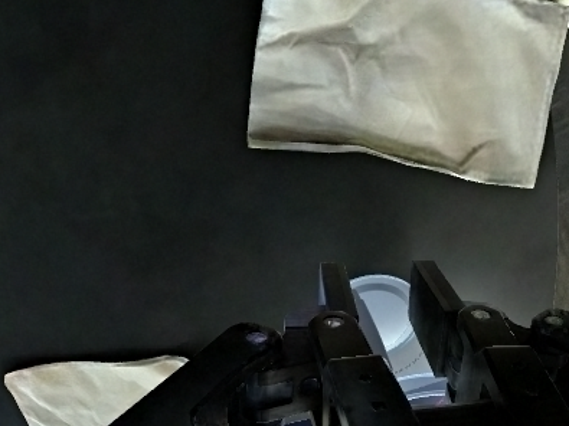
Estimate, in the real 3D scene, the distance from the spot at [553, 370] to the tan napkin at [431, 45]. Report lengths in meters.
0.183

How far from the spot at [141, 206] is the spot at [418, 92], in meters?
0.158

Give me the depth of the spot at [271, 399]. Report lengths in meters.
0.124

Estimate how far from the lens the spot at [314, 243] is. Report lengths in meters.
0.306

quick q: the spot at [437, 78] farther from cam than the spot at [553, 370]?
yes

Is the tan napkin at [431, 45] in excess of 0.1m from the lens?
yes

